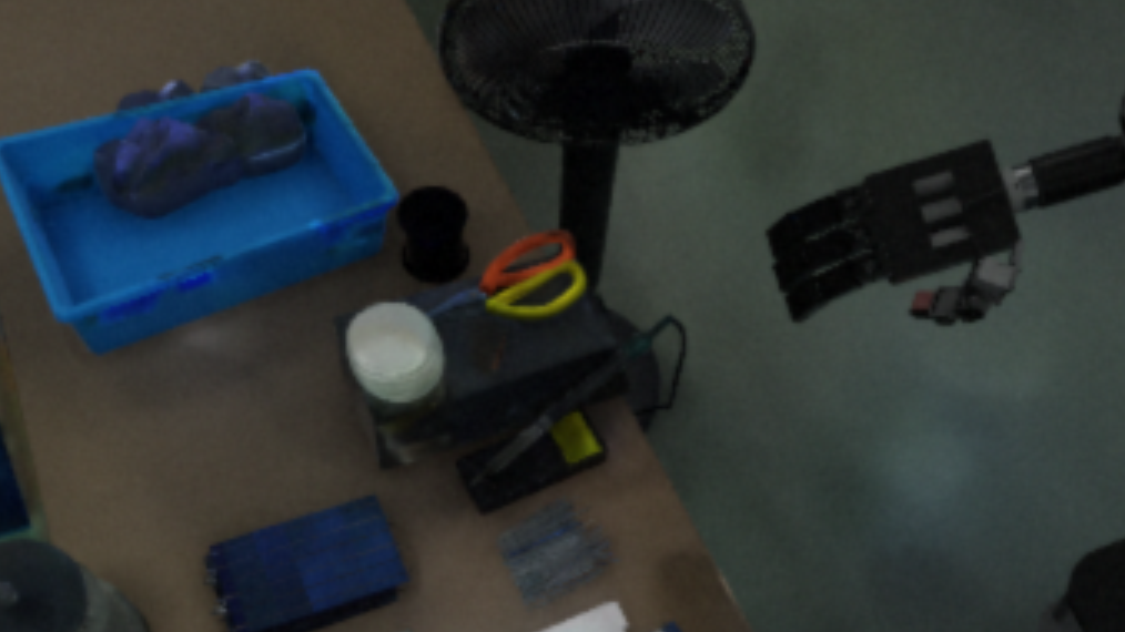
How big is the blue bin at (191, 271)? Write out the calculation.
Actual size ≈ 36.8 cm
Opposite edges: (30, 253), (359, 133)
Size in the image = √((359 − 30)² + (253 − 133)²) = 350 px
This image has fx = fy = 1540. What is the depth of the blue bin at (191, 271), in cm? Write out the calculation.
Distance = focal length × actual size / size in the image = 1540 × 36.8 / 350 = 161.9 cm
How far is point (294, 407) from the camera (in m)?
1.64
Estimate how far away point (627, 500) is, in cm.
162.9
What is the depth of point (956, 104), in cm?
301.8
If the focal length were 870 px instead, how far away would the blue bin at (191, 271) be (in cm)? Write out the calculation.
Distance = focal length × actual size / size in the image = 870 × 36.8 / 350 = 91.5 cm
